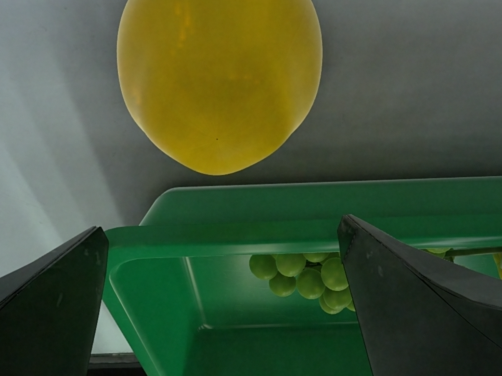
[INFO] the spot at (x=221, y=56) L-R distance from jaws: right by 0.4 centimeters
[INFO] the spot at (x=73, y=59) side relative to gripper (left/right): left
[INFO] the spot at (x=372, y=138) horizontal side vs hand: right
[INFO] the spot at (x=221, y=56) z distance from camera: 10.8 centimeters
